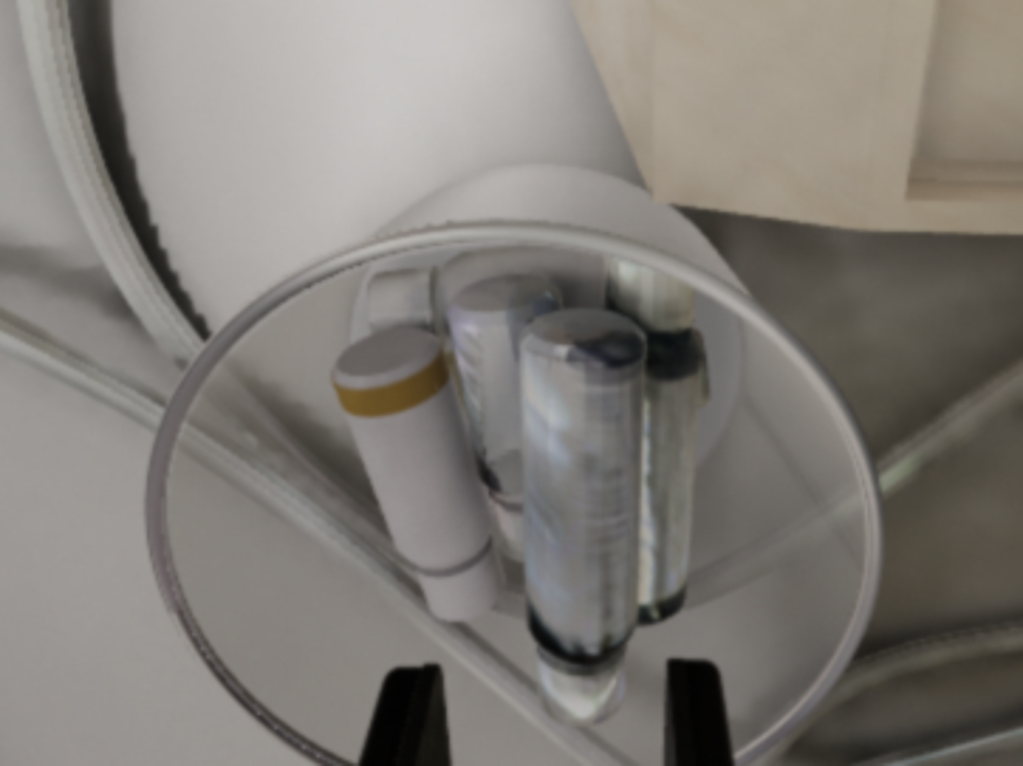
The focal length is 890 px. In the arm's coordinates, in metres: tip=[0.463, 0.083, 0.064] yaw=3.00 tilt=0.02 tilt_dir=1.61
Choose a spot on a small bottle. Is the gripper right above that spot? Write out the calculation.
Small bottle: pixel (385, 377)
Where the gripper would land: (567, 517)
Gap right in the image ≈ -0.033 m
Gap up in the image ≈ 0.018 m
Image right, in the arm's axes = (cos(yaw), sin(yaw)) = (cos(3.00), sin(3.00)) = (-0.990, 0.141)
Image up, in the arm's axes = (-sin(yaw), cos(yaw)) = (-0.141, -0.990)
Move = gap right × image right + gap up × image up = -0.033 × (-0.990, 0.141) + 0.018 × (-0.141, -0.990) = (0.030, -0.022) m
New position = tip + move = (0.463, 0.083) + (0.030, -0.022) = (0.493, 0.061) m
Distance to move = √(0.030² + (-0.022)²) = 0.037 m
Lined up (within 0.02 m)? 0.037 ≥ 0.02, so no
